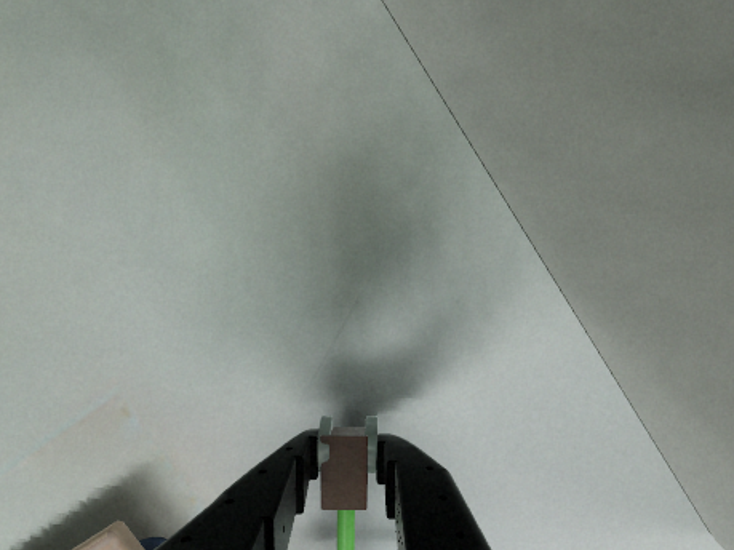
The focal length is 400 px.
Depth estimate for the surface at <413, 51>, please. In millimetres, please. Answer: About 105 millimetres.
Depth estimate for the surface at <509, 491>, please. In millimetres, please. Answer: About 121 millimetres.
Depth estimate for the surface at <331, 21>, please. In millimetres, please. Answer: About 105 millimetres.
Depth estimate for the surface at <192, 429>, please. In millimetres, please. Answer: About 124 millimetres.
